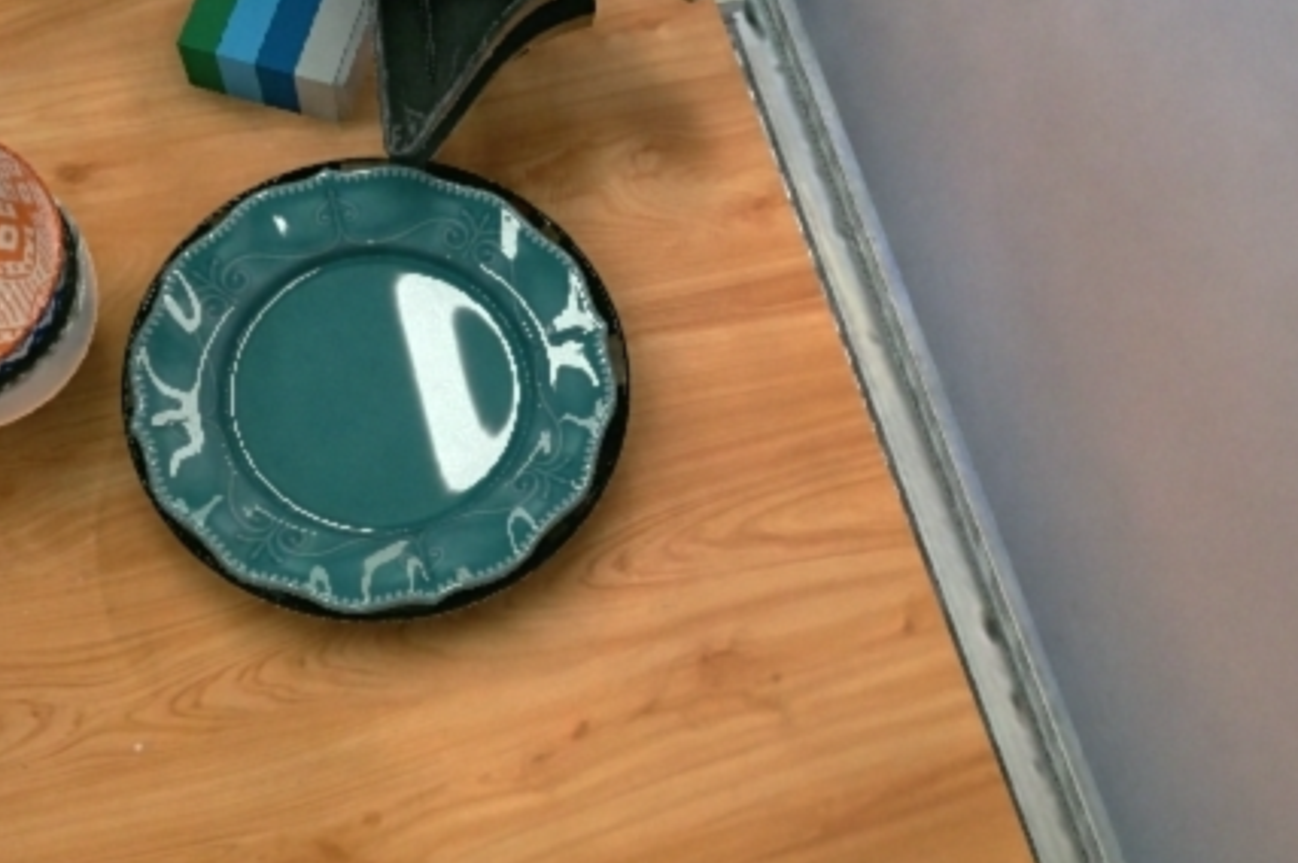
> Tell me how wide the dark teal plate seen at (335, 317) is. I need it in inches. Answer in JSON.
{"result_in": 8.0}
